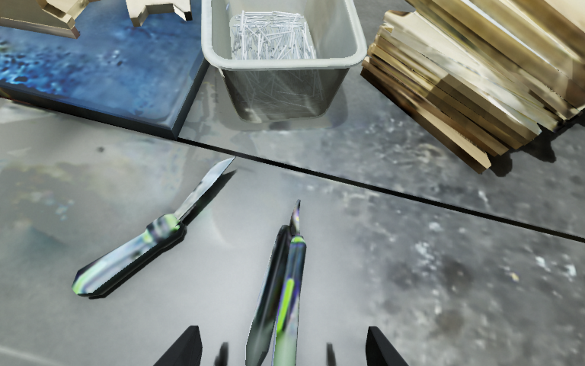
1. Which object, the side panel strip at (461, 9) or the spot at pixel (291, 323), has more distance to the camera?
The side panel strip at (461, 9).
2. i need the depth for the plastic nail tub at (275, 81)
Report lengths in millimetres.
232 millimetres.
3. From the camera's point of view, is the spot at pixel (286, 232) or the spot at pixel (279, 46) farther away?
The spot at pixel (279, 46).
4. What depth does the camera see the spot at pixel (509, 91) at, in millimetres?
231 millimetres.
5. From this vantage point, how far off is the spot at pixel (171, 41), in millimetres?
291 millimetres.
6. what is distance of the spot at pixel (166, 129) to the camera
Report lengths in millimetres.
249 millimetres.
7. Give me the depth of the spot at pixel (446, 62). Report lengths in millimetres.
246 millimetres.
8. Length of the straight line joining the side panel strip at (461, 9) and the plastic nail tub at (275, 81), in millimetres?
149 millimetres.
